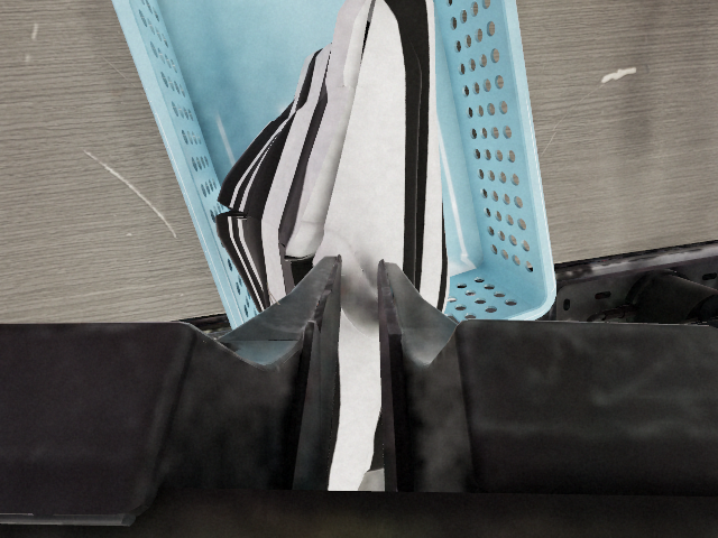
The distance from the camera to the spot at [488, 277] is 15.1 in.
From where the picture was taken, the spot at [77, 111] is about 12.5 in away.
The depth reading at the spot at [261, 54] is 13.0 in.
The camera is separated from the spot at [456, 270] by 15.7 in.
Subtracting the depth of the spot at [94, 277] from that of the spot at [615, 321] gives 3.5 in.
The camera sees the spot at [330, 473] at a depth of 7.7 in.
